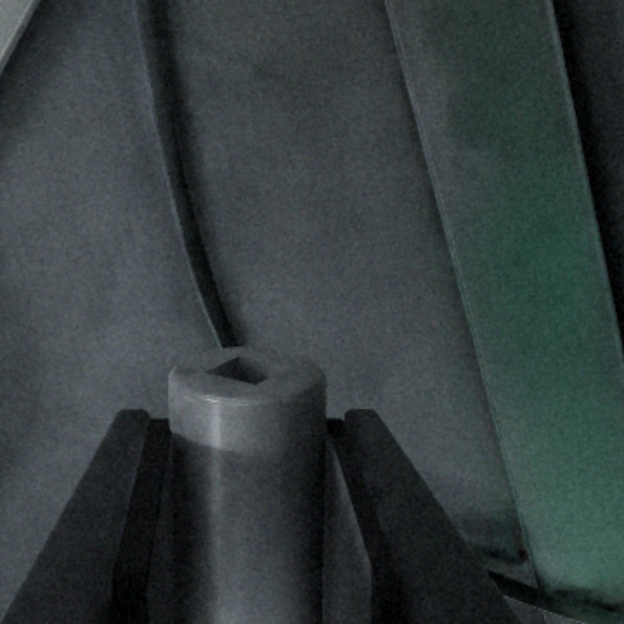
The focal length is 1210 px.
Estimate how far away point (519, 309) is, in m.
0.22
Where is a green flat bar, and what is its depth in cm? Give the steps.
Position in the image: (503, 158)
Endpoints: (468, 324), (609, 288)
Size in the image = √((609 − 468)² + (324 − 288)²) = 146 px
True size ≈ 2.6 cm
Depth = focal length × true size / size in the image = 1210 × 2.6 / 146 = 21.5 cm
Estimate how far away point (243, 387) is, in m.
0.14
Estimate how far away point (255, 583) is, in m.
0.14
